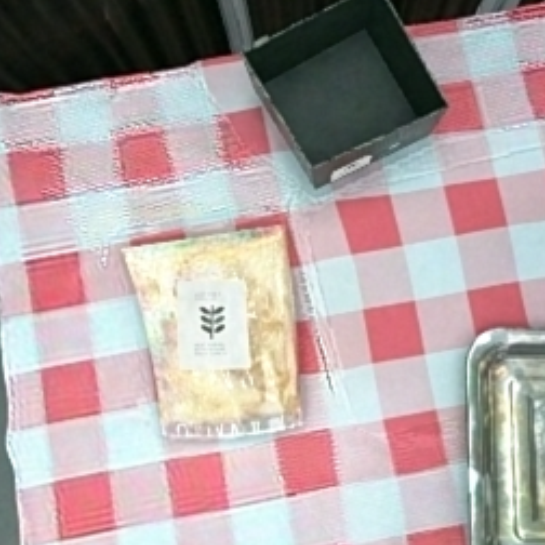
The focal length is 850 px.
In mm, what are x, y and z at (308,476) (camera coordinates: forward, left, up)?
(633, -27, -147)

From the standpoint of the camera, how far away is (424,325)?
64.0 cm

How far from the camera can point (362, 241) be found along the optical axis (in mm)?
650

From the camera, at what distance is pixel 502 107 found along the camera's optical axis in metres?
0.66

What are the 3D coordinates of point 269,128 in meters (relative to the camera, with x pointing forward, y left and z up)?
(0.664, 0.003, 0.114)

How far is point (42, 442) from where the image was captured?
64.8cm

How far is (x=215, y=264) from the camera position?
2.075 feet

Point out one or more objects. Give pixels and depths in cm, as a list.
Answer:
- black open box (379,83): 66.1 cm

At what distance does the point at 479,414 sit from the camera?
61.2 cm

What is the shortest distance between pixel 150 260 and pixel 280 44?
0.19 metres

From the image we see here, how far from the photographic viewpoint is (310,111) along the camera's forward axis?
2.171ft

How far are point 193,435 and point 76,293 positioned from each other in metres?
0.14

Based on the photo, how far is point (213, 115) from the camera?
668 millimetres

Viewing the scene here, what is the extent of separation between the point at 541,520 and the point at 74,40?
0.62 meters

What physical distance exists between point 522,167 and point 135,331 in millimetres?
322
